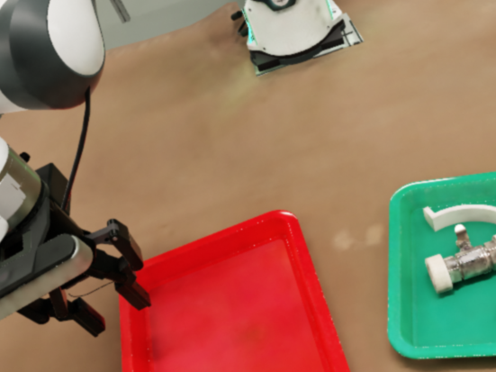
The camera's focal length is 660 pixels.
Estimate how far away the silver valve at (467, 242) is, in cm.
78.5
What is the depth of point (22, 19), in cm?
50.2
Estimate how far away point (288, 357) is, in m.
0.787
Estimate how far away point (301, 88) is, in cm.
115.5
